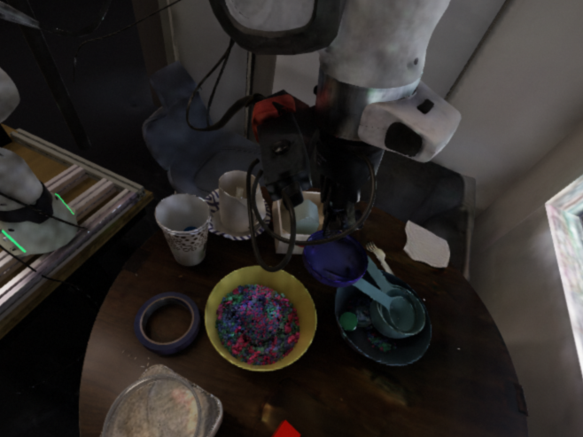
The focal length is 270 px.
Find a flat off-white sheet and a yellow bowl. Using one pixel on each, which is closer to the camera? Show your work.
Flat off-white sheet: pixel (424, 245), depth: about 66.5 cm
Yellow bowl: pixel (243, 276), depth: about 47.7 cm
Depths: 47.7 < 66.5
Answer: yellow bowl
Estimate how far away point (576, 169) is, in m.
1.133
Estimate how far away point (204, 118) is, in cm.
169.9
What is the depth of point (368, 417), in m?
0.431
